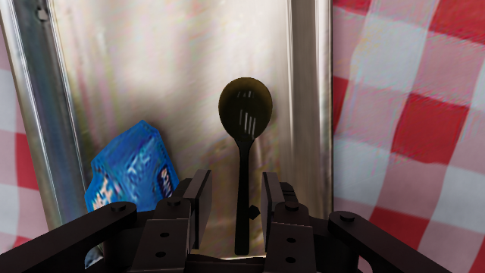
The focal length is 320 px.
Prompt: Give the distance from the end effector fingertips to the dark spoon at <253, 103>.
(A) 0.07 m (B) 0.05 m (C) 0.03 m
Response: (A)

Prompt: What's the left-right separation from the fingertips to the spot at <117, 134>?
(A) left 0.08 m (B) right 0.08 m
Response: (A)

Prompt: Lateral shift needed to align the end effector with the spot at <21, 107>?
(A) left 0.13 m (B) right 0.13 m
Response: (A)

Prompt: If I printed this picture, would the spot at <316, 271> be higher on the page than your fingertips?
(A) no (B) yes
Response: (A)

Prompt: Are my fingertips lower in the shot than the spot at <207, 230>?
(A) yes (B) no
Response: (B)

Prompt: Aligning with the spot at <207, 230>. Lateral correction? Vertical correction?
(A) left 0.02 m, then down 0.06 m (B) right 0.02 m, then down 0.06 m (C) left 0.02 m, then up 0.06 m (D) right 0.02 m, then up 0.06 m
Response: (A)

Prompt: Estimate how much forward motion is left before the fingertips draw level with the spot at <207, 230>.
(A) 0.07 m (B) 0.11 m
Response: (A)

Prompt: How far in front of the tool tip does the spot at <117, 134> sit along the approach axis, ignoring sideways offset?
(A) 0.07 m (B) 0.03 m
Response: (A)

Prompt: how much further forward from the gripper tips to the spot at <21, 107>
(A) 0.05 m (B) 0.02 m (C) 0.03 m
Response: (A)

